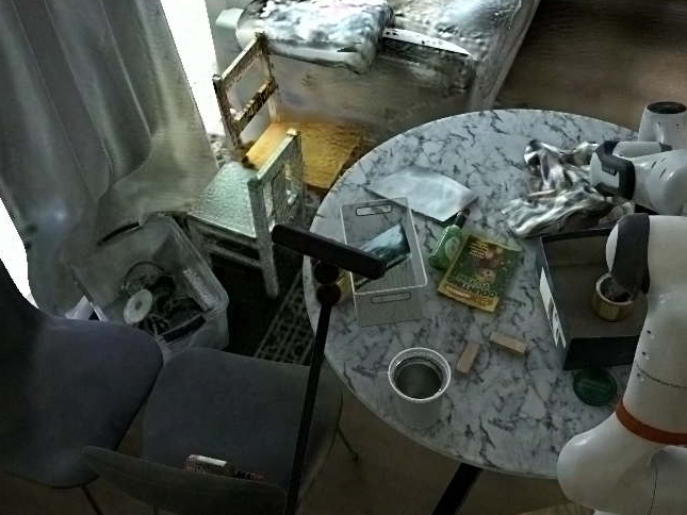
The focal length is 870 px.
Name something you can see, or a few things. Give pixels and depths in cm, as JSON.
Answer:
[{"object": "flat sheet", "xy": [428, 184], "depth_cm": 210.5}, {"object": "book", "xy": [483, 279], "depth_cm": 191.8}]

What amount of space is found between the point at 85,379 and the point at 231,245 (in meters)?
0.958

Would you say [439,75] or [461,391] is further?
[439,75]

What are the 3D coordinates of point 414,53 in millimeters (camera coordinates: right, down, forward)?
(231, -661, 2810)

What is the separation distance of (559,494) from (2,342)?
1.531 meters

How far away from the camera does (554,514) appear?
159.7 centimetres

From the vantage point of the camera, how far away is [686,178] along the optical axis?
1.167 metres

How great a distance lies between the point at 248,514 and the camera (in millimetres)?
1742

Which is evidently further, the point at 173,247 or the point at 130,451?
the point at 173,247

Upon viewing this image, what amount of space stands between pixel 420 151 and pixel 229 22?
1.119m

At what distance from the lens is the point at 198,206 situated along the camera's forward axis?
276.3cm

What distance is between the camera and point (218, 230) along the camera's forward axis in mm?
2708

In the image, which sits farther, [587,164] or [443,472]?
[443,472]

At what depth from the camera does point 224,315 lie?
2618 millimetres

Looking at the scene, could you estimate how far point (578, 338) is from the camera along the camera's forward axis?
65.86 inches

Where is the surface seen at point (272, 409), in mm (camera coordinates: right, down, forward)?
(-171, 364, 2079)

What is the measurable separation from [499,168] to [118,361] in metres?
1.064

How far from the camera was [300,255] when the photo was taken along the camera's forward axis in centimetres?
296.9
